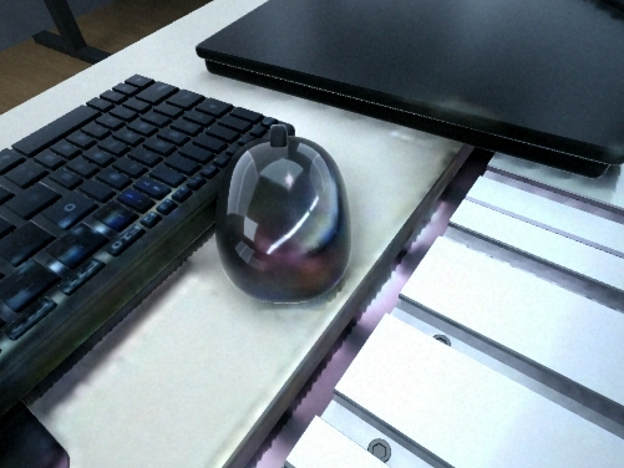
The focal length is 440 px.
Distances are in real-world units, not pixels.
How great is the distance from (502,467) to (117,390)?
109 millimetres

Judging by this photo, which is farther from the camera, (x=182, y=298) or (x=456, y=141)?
(x=456, y=141)

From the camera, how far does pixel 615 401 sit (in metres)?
0.123

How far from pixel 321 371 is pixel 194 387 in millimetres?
45

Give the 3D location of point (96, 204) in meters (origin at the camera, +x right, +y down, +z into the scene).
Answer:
(-0.079, -0.011, 0.162)

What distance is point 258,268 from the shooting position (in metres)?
0.136

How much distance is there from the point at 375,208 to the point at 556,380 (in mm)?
84

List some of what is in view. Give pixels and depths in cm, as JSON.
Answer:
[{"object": "mouse", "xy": [305, 217], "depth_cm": 13.8}]

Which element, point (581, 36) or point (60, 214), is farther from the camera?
point (581, 36)

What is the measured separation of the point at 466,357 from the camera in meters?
0.134

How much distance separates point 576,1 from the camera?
0.247m

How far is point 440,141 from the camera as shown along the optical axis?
0.201 m

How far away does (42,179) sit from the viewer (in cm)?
17.8

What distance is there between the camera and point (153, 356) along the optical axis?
0.139 metres

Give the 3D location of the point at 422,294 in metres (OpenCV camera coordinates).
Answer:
(0.038, 0.020, 0.150)

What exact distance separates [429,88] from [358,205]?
0.067m

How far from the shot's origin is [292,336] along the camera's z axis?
0.140 meters

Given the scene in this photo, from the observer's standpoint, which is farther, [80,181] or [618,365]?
[80,181]
